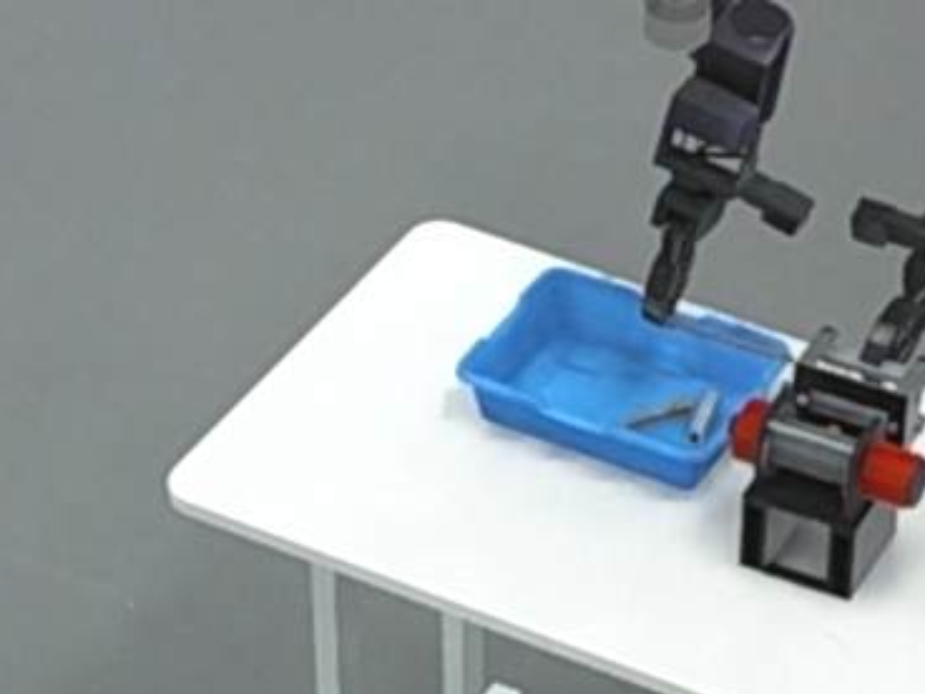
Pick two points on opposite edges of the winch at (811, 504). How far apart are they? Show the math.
True span ≈ 23.3 cm
Endpoints: (788, 583), (851, 376)
Apparent span = sqrt((851 - 788)^2 + (583 - 376)^2) = 216 px
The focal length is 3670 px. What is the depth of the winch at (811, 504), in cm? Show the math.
Depth = focal length * true span / apparent span = 3670 * 23.3 / 216 = 395.9 cm
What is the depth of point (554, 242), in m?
5.662
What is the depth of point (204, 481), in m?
4.037
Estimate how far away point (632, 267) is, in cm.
562.3
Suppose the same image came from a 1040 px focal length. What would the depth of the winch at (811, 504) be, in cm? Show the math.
Depth = focal length * true span / apparent span = 1040 * 23.3 / 216 = 112.2 cm
